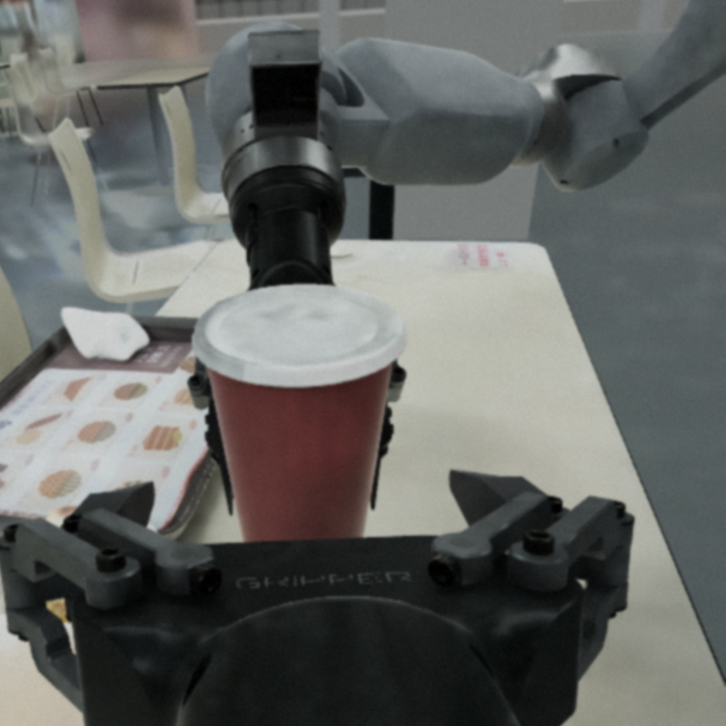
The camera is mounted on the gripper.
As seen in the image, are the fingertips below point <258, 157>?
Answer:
Yes.
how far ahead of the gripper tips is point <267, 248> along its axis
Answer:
About 6.3 inches.
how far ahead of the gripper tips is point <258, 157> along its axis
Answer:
About 7.4 inches.
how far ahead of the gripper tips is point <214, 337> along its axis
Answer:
About 1.9 inches.
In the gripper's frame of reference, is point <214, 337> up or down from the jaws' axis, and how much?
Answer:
Up: 1.7 inches.
